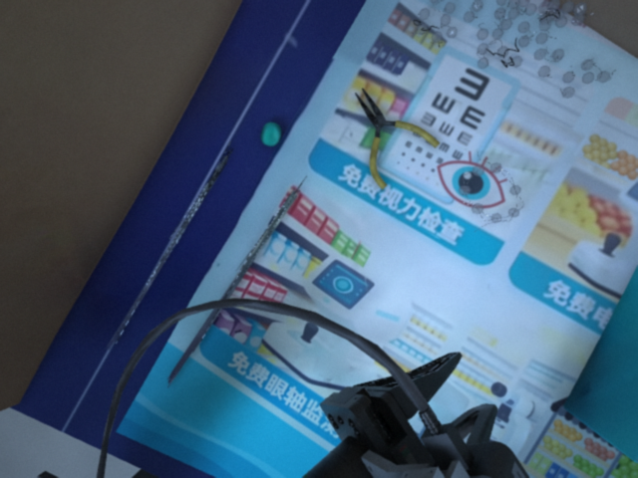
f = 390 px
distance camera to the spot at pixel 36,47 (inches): 12.1
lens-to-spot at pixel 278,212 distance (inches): 19.1
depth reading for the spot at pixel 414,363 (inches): 18.1
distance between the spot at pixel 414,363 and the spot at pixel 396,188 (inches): 8.3
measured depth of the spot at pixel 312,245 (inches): 19.0
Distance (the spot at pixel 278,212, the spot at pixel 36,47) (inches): 10.8
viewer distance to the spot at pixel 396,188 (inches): 18.6
